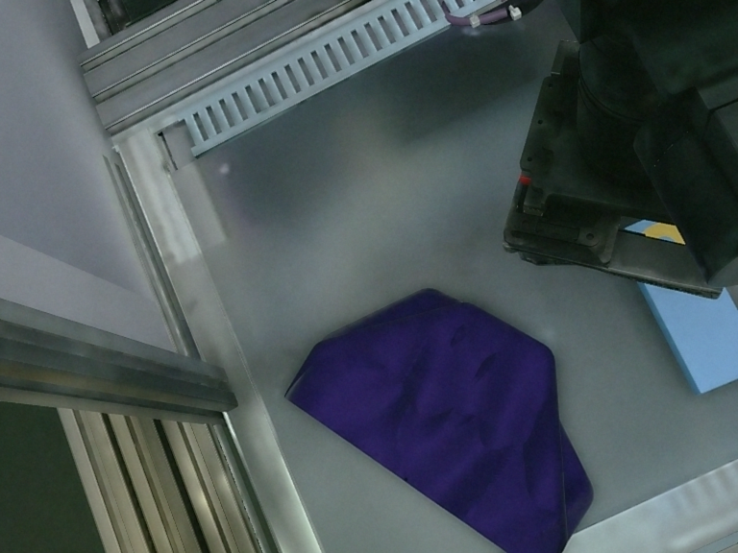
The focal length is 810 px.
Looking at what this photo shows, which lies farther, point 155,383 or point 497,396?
point 497,396

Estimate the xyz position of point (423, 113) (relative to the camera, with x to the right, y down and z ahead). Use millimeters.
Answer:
(38, -114, 565)

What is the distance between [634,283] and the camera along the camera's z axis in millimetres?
514

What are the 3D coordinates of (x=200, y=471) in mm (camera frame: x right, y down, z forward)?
(-115, 134, 551)

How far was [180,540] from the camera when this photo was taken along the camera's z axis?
1.787 ft

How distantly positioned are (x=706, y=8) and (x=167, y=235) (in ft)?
1.39

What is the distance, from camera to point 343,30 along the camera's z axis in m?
0.59

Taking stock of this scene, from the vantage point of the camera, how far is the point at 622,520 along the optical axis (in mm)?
482

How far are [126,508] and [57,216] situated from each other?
0.20 m

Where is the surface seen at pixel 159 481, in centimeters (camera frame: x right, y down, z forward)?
(-14.2, 13.9, 54.7)

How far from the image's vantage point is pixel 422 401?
0.52 metres

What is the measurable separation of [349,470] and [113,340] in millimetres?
191

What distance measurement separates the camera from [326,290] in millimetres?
551

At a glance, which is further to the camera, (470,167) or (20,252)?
(470,167)

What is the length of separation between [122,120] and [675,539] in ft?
1.57

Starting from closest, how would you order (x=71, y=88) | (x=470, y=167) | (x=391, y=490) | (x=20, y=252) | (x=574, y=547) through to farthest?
1. (x=20, y=252)
2. (x=574, y=547)
3. (x=391, y=490)
4. (x=470, y=167)
5. (x=71, y=88)

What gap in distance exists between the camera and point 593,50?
11.12 inches

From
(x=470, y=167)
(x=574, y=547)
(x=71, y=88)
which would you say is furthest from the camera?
(x=71, y=88)

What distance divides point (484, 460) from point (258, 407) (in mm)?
154

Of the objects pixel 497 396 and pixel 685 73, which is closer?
pixel 685 73

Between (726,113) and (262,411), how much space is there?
38.1cm

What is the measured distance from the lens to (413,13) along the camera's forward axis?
0.59m

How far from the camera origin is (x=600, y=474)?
49.4 centimetres
